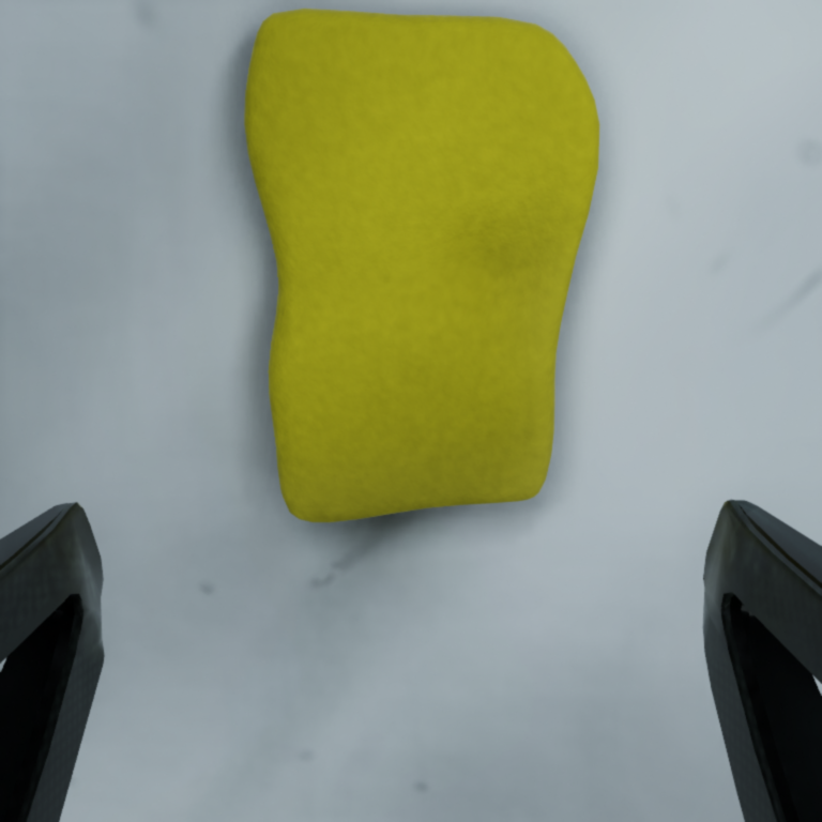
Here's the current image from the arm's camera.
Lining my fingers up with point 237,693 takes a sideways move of 4.3cm left.
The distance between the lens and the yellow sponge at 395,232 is 13.7cm.
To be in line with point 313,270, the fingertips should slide 1.6cm left.
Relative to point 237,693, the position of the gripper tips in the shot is higher.
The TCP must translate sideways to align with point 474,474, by 1.5cm right.
